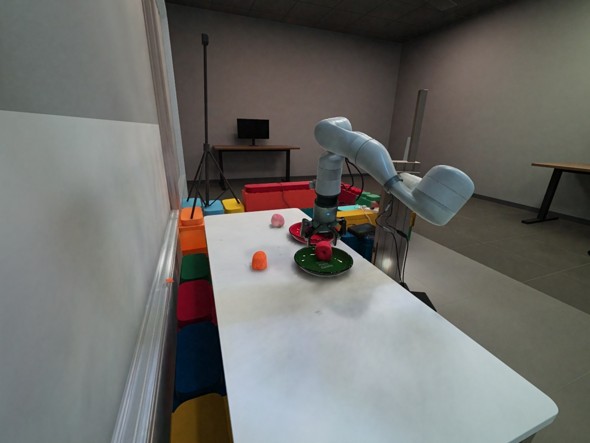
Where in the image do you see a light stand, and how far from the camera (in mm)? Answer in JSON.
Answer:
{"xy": [205, 42], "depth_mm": 1530}

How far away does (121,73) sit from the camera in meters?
0.799

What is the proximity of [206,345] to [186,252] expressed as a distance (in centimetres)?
90.3

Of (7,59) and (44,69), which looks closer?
(7,59)

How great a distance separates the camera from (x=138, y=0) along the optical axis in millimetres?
1308

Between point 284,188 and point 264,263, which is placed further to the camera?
point 284,188

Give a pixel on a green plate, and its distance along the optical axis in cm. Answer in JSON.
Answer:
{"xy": [328, 268], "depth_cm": 96.2}

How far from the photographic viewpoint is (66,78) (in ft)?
1.396

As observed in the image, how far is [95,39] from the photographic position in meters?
0.586

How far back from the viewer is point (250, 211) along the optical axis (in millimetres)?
1882

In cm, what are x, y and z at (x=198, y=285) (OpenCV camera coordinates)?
(-45.1, 29.8, 120.2)

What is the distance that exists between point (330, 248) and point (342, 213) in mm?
1324

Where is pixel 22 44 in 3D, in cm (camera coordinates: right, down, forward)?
(-33.6, -21.7, 31.7)

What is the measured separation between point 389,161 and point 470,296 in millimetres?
1646

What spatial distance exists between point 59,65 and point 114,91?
0.334 metres

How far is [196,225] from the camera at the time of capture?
1.632m

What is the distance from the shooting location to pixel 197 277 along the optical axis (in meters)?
1.265

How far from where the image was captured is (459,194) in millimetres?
476

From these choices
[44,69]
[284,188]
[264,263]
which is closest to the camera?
[44,69]
